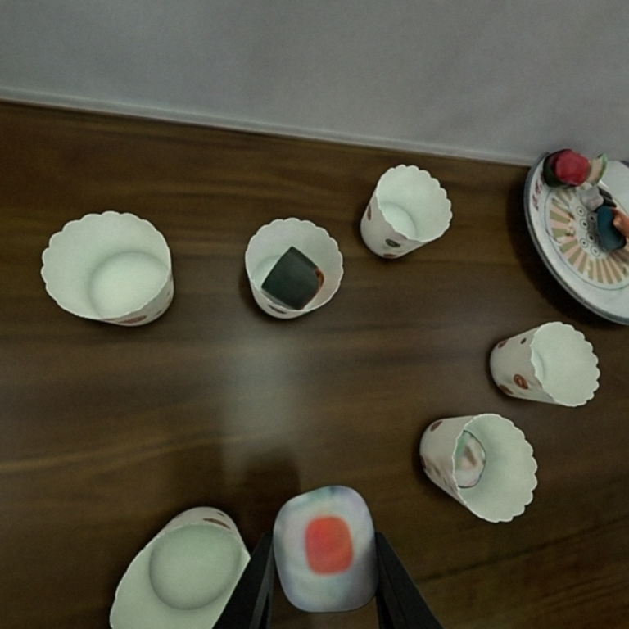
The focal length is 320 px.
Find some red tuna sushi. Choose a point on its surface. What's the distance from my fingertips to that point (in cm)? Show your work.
Where the fingertips would meet: pixel (323, 544), depth ~ 10.8 cm
Red tuna sushi: pixel (558, 166), depth ~ 29.3 cm
Forward = object depth - fingertip depth = 29.3 - 10.8 = 18.5 cm
Right of the fingertips ~ 22.4 cm
Down from the fingertips ~ -21.6 cm
Straight-line distance = sqrt(forward**2 + right**2 + down**2) = sqrt(18.5**2 + 22.4**2 + (-21.6)**2) = 36.2 cm
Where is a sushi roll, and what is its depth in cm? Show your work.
Location: (316, 530)
Edges: (273, 554), (375, 545)
Size in pixels = sqrt((375 - 273)**2 + (554 - 545)**2) = 102 px
True size ~ 3.3 cm
Distance = focal length * true size / size in pixels = 320 * 3.3 / 102 = 10.4 cm
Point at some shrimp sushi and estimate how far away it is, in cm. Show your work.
Location: (616, 223)
Edges: (612, 207), (612, 249)
Size in pixels = 249 - 207 = 42 px
True size ~ 4.0 cm
Distance = focal length * true size / size in pixels = 320 * 4.0 / 42 = 30.5 cm
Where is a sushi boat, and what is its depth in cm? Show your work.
Location: (300, 276)
Edges: (274, 265), (315, 295)
Size in pixels = sqrt((315 - 274)**2 + (295 - 265)**2) = 51 px
True size ~ 2.9 cm
Distance = focal length * true size / size in pixels = 320 * 2.9 / 51 = 18.2 cm
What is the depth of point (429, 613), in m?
0.07
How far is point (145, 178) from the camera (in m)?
0.23
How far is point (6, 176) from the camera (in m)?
0.21
